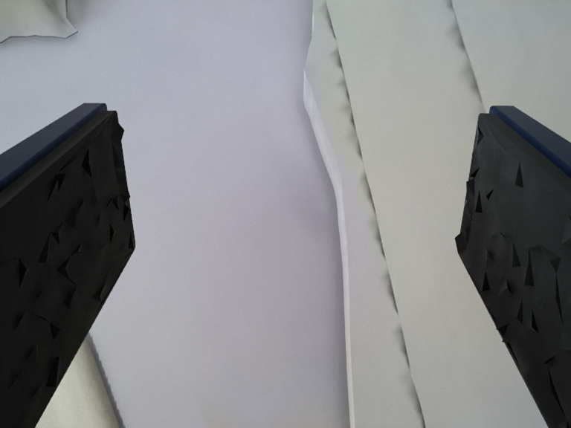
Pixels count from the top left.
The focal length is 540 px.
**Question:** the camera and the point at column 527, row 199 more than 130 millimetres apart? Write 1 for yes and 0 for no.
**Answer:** 0

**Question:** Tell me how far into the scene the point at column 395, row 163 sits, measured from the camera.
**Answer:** about 27.8 centimetres

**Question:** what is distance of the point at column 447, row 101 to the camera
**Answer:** about 25.7 centimetres

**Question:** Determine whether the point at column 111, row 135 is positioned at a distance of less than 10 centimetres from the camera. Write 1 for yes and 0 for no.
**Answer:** 1

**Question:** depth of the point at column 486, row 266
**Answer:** about 7.9 centimetres

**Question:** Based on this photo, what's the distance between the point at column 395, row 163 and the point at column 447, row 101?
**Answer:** about 4.0 centimetres

